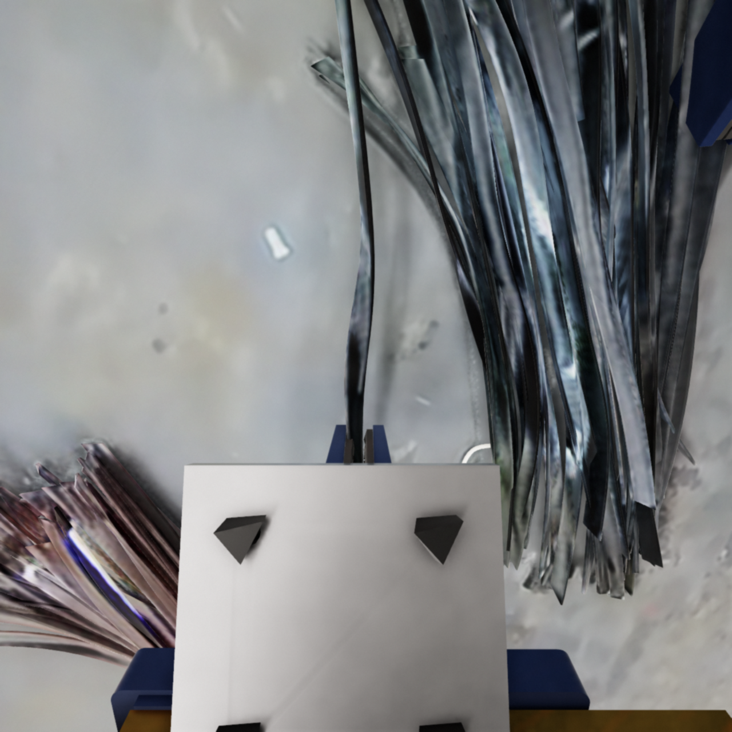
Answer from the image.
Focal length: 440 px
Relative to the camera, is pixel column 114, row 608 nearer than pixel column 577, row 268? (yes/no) No
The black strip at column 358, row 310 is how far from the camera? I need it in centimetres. About 13.2 centimetres from the camera.
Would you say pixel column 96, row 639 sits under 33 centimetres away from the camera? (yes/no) Yes
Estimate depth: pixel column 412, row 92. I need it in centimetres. Around 13.8 centimetres.
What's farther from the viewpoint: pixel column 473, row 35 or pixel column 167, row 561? That would be pixel column 167, row 561.
